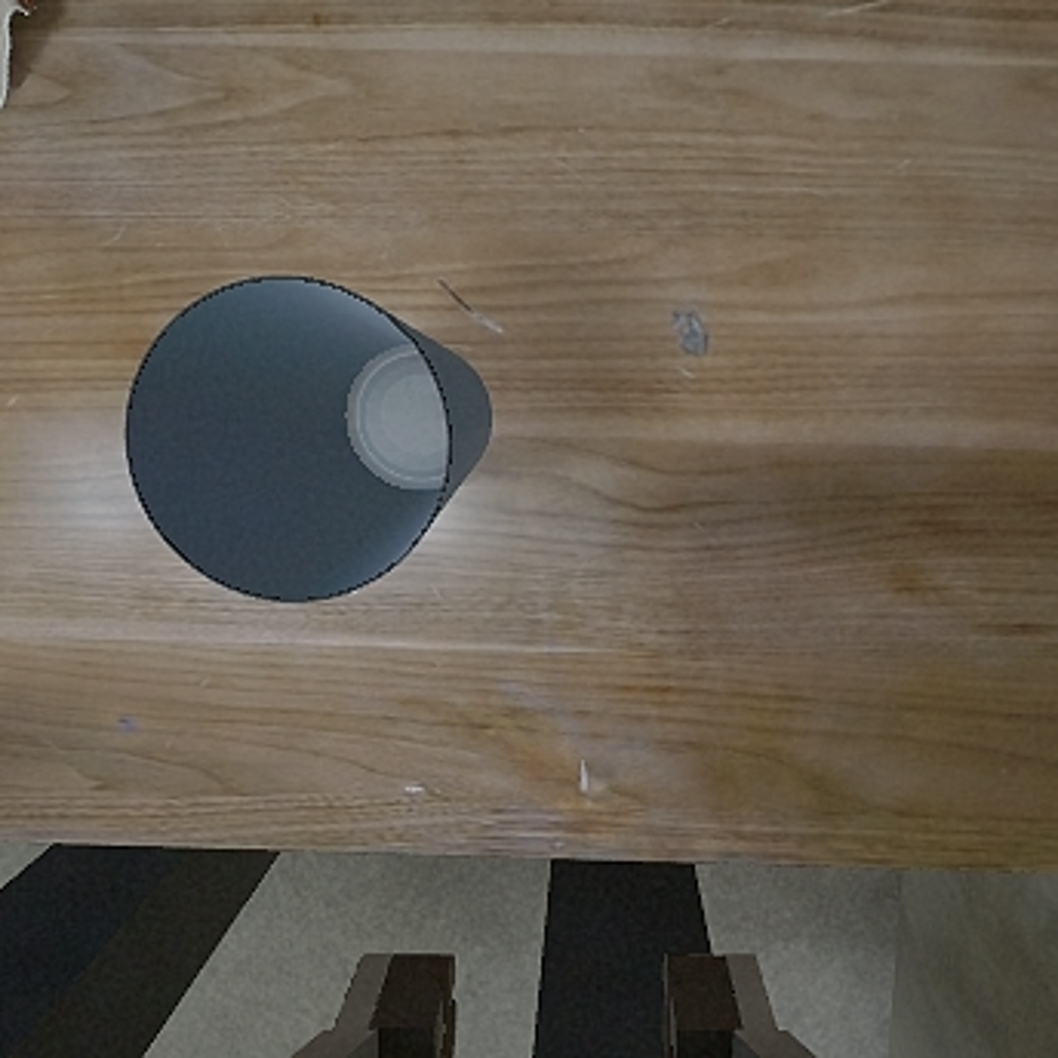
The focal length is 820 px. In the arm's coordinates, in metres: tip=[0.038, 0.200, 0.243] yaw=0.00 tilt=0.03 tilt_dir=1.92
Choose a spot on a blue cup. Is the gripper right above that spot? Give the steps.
Blue cup: at (229, 462)
Where the gripper would land: (583, 586)
Offset right in the picture: about -0.119 m
Offset up in the picture: about 0.071 m
Picture right, in the arm's axes = (cos(yaw), sin(yaw)) = (cos(0.00), sin(0.00)) = (1.000, 0.000)
Picture up, in the arm's axes = (-sin(yaw), cos(yaw)) = (0.000, 1.000)
Move = offset right * picture right + offset up * picture up = -0.119 * (1.000, 0.000) + 0.071 * (0.000, 1.000) = (-0.119, 0.071) m
Goal = tip + move = (0.038, 0.200) + (-0.119, 0.071) = (-0.081, 0.271) m
Length of the move = sqrt((-0.119)^2 + 0.071^2) = 0.139 m
Lined up (within 0.02 m)? 0.139 >= 0.02, so no
